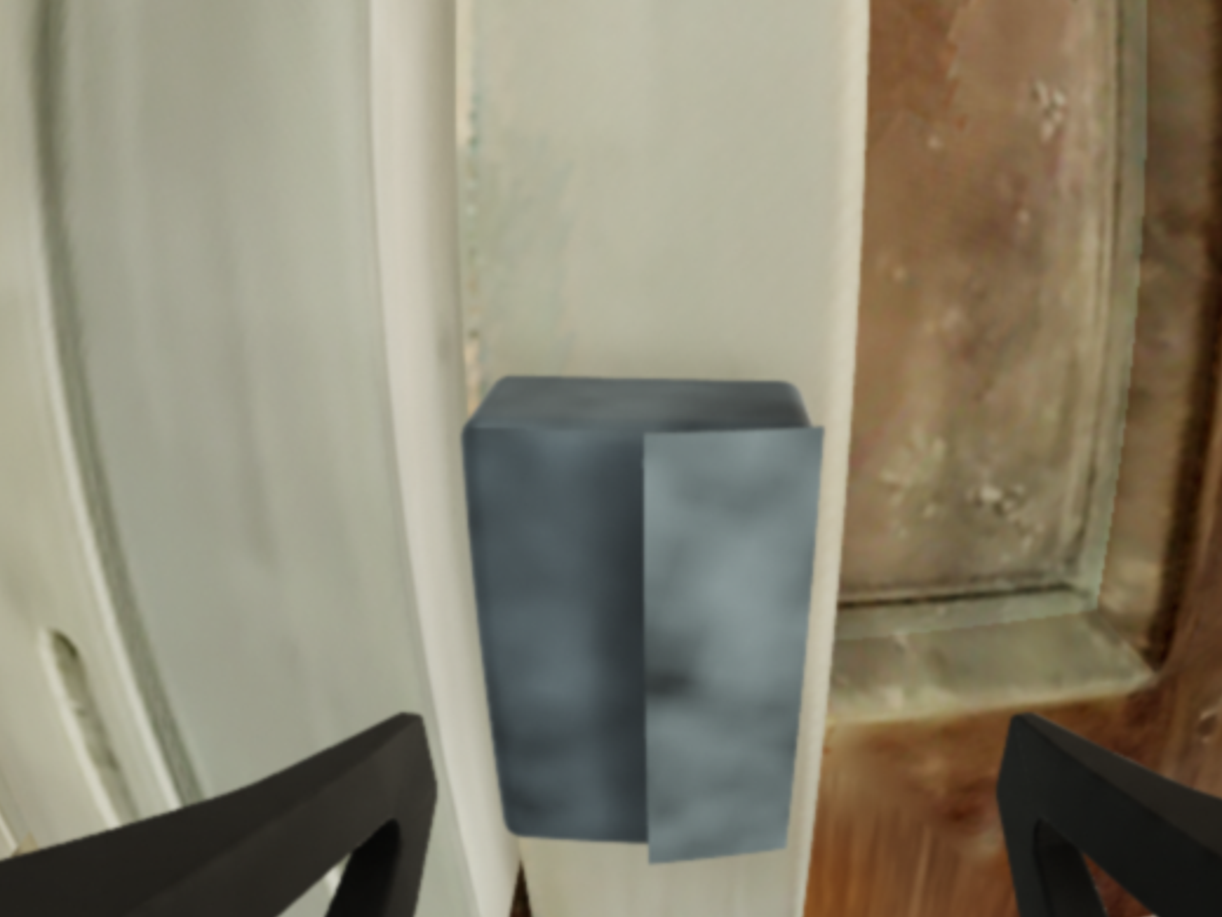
gripper opening for the blue-grey rectangular block at <581, 523> ... 51 mm
the blue-grey rectangular block at <581, 523> range from camera ... 125 mm
